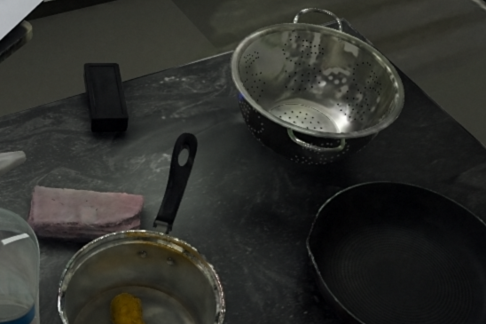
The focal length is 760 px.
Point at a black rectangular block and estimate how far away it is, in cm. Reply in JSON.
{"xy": [105, 114], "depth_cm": 108.5}
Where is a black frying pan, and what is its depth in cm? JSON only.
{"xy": [427, 264], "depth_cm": 101.1}
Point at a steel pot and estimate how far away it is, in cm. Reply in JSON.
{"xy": [176, 280], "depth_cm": 89.6}
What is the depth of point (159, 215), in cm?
87.1
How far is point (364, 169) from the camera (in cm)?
112.1
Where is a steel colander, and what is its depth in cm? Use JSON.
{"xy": [308, 112], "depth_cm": 116.6}
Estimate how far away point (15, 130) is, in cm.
107.7
